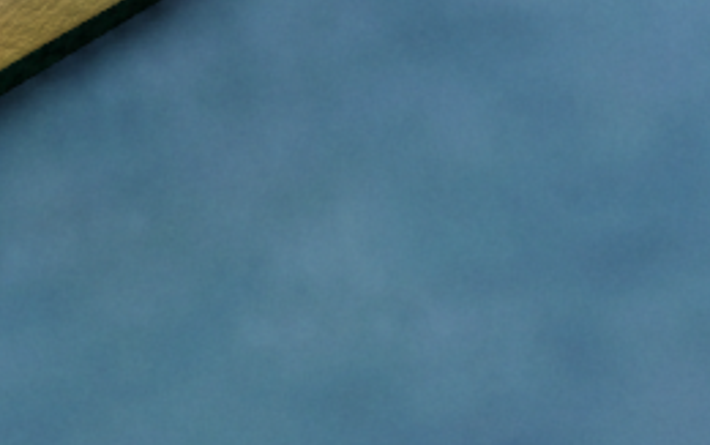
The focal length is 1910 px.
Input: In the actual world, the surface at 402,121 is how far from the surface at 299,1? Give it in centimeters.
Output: 2.4 cm.
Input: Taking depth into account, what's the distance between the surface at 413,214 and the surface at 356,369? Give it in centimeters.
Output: 2.3 cm.
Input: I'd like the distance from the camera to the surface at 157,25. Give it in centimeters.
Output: 25.4 cm.
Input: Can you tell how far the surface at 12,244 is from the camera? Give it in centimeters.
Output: 23.7 cm.
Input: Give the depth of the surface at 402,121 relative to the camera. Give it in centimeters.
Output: 24.5 cm.
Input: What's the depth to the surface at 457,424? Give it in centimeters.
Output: 22.4 cm.
